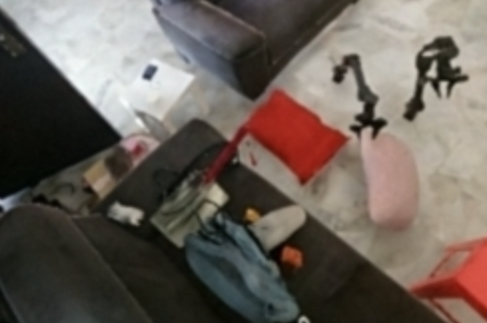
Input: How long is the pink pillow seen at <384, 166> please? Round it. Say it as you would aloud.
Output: Forty-seven centimetres
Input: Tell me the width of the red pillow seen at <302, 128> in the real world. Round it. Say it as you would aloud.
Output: Thirty-five centimetres
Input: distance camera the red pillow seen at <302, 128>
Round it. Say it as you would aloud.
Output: One hundred ninety-three centimetres
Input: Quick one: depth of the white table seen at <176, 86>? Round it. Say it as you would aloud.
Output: One hundred ninety-two centimetres
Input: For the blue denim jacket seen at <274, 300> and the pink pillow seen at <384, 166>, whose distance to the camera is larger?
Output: The pink pillow
